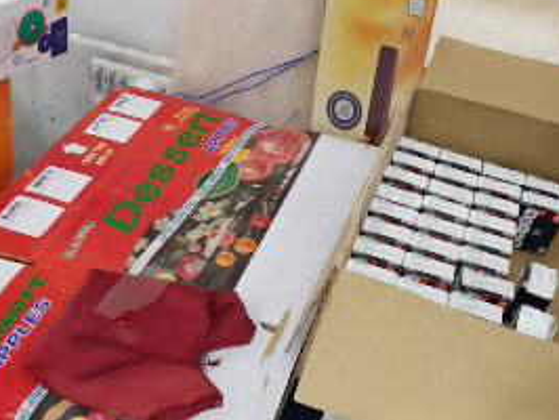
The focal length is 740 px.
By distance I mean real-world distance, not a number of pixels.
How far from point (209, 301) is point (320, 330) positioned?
0.182 meters

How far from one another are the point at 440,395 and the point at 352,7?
594mm

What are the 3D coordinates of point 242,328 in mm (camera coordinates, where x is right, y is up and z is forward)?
(-35, -113, 695)

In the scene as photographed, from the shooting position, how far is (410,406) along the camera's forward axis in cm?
52.1

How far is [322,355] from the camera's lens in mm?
543

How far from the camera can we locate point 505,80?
940mm

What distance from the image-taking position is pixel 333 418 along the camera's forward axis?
0.644 metres

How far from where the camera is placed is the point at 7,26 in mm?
798

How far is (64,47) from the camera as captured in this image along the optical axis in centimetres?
90.1

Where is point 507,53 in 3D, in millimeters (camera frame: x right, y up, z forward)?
(285, 193, 994)

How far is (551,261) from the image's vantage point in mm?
894

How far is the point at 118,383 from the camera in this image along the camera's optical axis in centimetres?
62.0

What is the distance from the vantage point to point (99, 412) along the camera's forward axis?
0.615 meters

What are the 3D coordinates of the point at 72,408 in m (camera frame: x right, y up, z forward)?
(-0.180, -0.173, 0.617)

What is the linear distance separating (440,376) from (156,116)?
2.074 ft

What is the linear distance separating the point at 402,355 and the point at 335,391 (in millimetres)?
61
